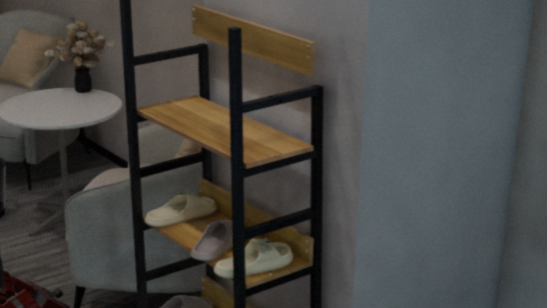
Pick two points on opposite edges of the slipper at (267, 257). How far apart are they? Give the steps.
Actual span ≈ 9.3 cm
Opposite edges: (263, 239), (270, 270)
Span in pixels = √((270 − 263)² + (270 − 239)²) = 32 px
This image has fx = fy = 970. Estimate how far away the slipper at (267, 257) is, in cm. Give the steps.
Distance = focal length × actual span ÷ span in pixels = 970 × 9.3 ÷ 32 = 281.9 cm
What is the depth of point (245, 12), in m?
2.940
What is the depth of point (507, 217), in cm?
315.8
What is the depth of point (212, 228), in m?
3.037
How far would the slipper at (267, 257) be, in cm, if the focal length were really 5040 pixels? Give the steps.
Distance = focal length × actual span ÷ span in pixels = 5040 × 9.3 ÷ 32 = 1464.8 cm
